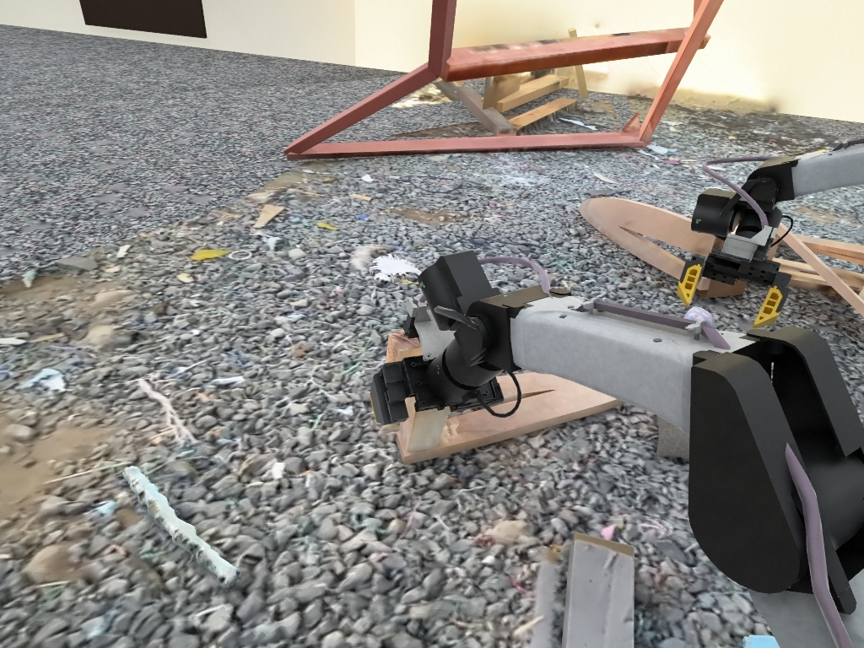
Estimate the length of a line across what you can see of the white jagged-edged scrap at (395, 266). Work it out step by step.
Actual size ~ 9.4 cm
Opposite edges: (369, 272), (413, 263)
Size in the image = sqrt((413 - 369)**2 + (272 - 263)**2) = 45 px
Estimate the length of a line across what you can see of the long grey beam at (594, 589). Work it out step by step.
Actual size ~ 6.7 cm
Opposite edges: (566, 589), (634, 590)
Size in the image = sqrt((634 - 566)**2 + (590 - 589)**2) = 68 px
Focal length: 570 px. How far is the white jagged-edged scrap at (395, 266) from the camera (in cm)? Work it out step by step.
Depth = focal length * actual size / size in the image = 570 * 9.4 / 45 = 119.1 cm
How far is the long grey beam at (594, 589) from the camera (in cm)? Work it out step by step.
Depth = focal length * actual size / size in the image = 570 * 6.7 / 68 = 56.2 cm
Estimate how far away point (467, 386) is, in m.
0.600
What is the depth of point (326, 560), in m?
0.621
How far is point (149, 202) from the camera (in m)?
1.400
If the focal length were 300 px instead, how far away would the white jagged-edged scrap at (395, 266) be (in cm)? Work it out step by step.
Depth = focal length * actual size / size in the image = 300 * 9.4 / 45 = 62.7 cm
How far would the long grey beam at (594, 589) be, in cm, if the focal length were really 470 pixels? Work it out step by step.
Depth = focal length * actual size / size in the image = 470 * 6.7 / 68 = 46.3 cm
